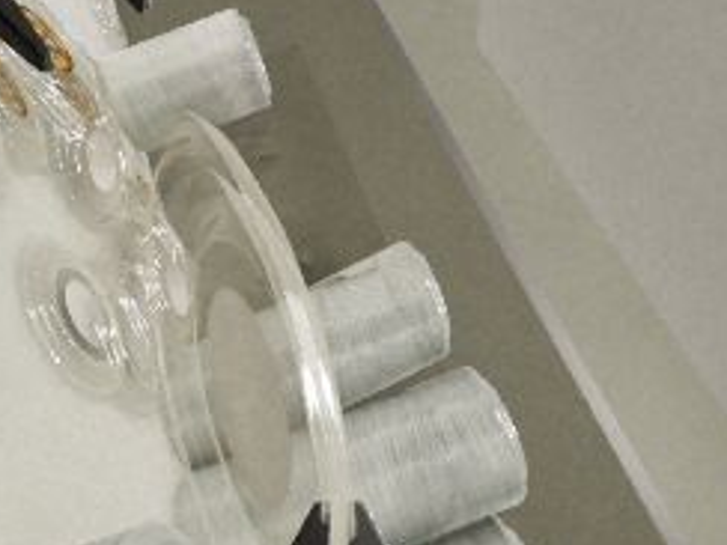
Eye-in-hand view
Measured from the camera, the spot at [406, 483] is 0.491 m away.
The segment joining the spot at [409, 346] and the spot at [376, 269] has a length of 0.098 m.
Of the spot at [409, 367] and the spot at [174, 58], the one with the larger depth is the spot at [174, 58].
